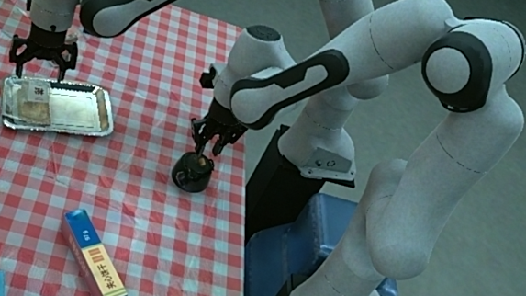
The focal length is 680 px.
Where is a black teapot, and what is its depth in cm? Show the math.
Position in the image: (187, 177)
Opposite edges: (174, 165), (210, 179)
Size in the image = sqrt((210 - 174)**2 + (179 - 165)**2) = 39 px
Real size ~ 9.0 cm
Distance from the camera = focal length * real size / size in the image = 680 * 9.0 / 39 = 156.9 cm
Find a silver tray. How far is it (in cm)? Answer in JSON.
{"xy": [93, 115], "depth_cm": 163.7}
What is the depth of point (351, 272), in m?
1.288
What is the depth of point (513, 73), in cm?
109.7
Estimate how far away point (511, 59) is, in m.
1.035
